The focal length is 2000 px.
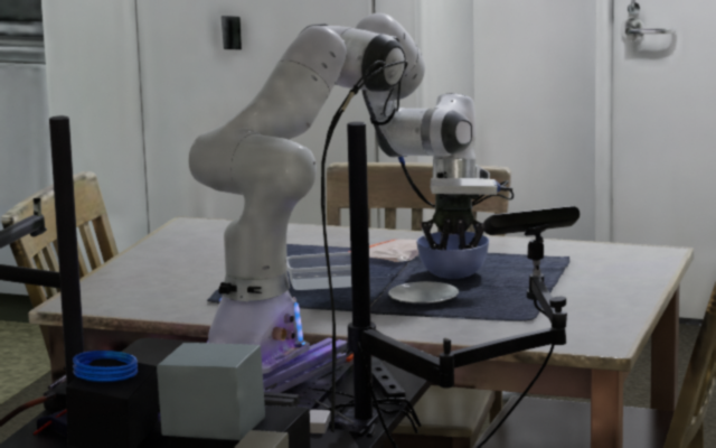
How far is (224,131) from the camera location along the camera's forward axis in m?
3.505

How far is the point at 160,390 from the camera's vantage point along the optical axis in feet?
10.060

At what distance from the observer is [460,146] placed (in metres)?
3.998

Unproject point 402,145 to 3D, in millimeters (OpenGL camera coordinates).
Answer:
(89, 158, -4016)

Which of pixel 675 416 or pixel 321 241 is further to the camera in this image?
pixel 321 241

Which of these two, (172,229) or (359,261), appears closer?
(359,261)

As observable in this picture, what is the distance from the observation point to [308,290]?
4058 millimetres

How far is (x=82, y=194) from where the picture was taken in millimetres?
4461

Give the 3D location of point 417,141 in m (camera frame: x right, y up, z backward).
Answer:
(0.120, 0.164, -3.996)

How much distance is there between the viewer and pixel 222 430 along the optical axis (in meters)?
3.048

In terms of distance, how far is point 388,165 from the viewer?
14.988 ft

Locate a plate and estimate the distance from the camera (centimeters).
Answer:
(401,291), 401.3 centimeters

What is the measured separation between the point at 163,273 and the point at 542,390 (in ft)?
3.022

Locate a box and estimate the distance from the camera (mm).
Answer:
(195, 403), 3052 mm

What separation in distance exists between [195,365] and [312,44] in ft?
2.500

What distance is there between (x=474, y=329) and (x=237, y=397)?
87.1 cm

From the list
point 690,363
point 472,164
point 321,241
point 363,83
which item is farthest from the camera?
point 321,241

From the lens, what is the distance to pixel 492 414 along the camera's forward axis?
4.535 meters

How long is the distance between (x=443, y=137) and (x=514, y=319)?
1.314 feet
